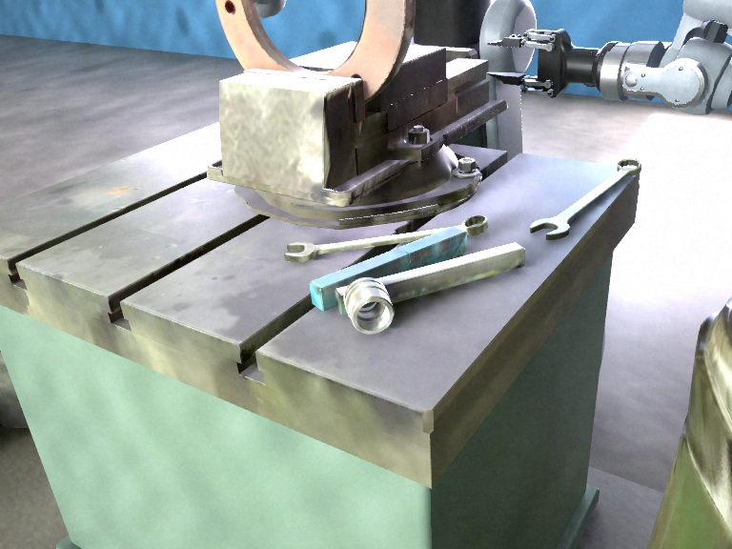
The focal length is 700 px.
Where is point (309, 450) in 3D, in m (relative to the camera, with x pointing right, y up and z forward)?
(-0.052, -0.161, 0.646)

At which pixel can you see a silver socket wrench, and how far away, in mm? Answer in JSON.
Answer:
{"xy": [404, 290], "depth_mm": 638}

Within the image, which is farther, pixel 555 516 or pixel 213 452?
pixel 555 516

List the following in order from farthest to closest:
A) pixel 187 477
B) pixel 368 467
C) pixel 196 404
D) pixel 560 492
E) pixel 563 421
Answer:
pixel 560 492 > pixel 563 421 > pixel 187 477 > pixel 196 404 > pixel 368 467

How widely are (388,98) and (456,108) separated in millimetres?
174

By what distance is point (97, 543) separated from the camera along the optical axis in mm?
1068

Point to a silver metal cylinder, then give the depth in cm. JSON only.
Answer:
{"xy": [370, 286], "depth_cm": 59.9}

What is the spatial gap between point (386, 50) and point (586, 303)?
1.331 ft

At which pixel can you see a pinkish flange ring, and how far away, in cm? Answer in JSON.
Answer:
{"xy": [392, 46], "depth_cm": 72.1}

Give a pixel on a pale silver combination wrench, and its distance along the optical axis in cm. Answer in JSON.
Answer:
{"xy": [308, 255], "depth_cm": 73.0}

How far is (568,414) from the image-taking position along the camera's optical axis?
938mm

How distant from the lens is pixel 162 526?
2.970 ft

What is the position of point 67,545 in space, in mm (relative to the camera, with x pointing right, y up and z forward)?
(-479, -435, 1130)

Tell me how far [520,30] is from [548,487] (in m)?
0.74

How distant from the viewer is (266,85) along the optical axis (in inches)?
30.07

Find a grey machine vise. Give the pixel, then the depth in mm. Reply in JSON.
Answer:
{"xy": [271, 158], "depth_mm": 780}

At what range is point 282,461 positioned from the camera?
68.0cm

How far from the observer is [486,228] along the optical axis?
2.493 ft

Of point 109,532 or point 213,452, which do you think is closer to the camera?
point 213,452

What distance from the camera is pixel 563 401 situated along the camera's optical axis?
0.90 metres

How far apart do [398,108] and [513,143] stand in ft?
1.91

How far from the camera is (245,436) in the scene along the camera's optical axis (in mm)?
698
